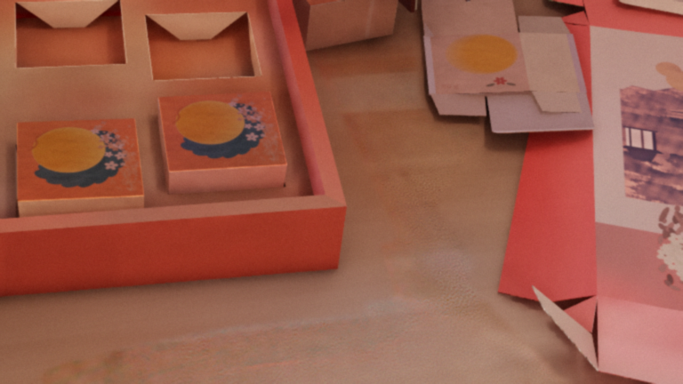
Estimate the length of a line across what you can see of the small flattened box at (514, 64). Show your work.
Actual span ~ 13.0 cm
Edges: (427, 68), (579, 62)
Span in the image = sqrt((579 - 427)**2 + (68 - 62)**2) = 152 px
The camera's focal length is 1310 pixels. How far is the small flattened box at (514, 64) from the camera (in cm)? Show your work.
Depth = focal length * actual span / span in the image = 1310 * 13.0 / 152 = 112.0 cm
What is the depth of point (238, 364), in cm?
86.2
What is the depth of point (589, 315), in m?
0.90
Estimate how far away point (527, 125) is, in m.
1.04
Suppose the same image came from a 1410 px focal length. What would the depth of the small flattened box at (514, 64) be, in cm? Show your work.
Depth = focal length * actual span / span in the image = 1410 * 13.0 / 152 = 120.6 cm
